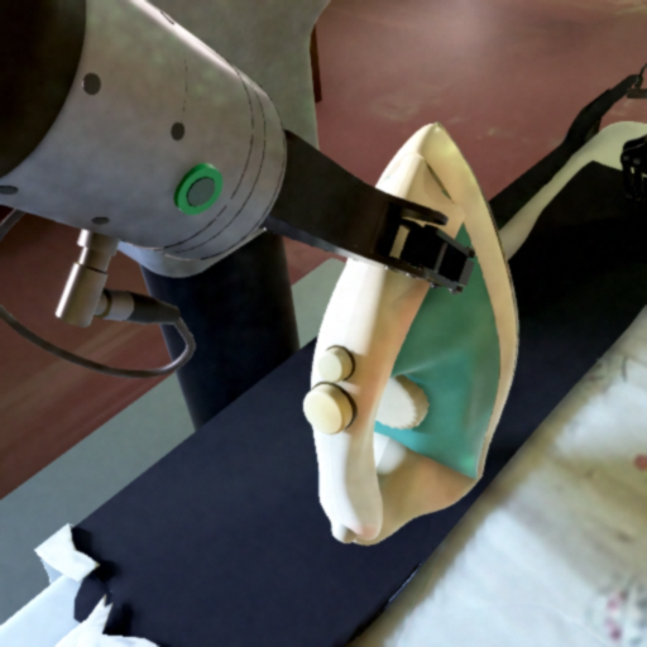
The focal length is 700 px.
If you measured straight from the surface at (502, 594) to the surface at (114, 446) with a ruler, what would you get, in cm? No need to be exact. Number only. -> 124
How distant is the surface at (192, 139) from the surface at (277, 41), in cm? No need to be exact. Number only. -> 34
distance camera the surface at (114, 446)
Measure in cm. No need to be exact. Number only. -> 154
depth check: the surface at (502, 594) vs the surface at (163, 483), which is farther -> surface at (163, 483)
What's the depth of the surface at (123, 502) in this frame, in cm? No need to be exact. Number only. -> 51
Relative to the camera, is the surface at (192, 139) nearer than the surface at (277, 41)? (Y/N) -> Y
Please report the distance between the lens and the surface at (566, 412). Measure in cm. No need to be exact. Number only. -> 55
